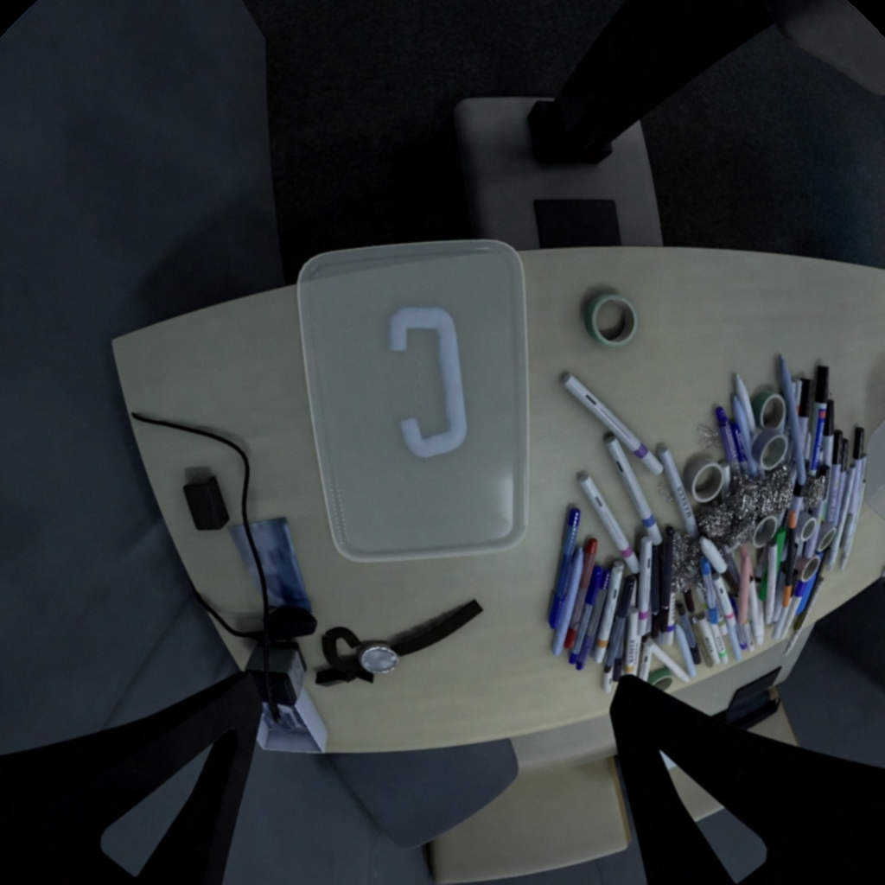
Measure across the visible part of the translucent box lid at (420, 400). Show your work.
Actual size ≈ 17.8 cm
Endpoints: (310, 409), (528, 392)
Size in the image = √((528 - 310)² + (409 - 392)²) = 219 px
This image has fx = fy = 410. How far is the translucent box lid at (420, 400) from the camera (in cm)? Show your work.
Depth = focal length × actual size / size in the image = 410 × 17.8 / 219 = 33.3 cm
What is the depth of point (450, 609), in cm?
40.3
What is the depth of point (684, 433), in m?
0.358
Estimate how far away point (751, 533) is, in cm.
37.2
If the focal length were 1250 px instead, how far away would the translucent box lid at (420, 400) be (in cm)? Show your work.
Depth = focal length × actual size / size in the image = 1250 × 17.8 / 219 = 101.6 cm
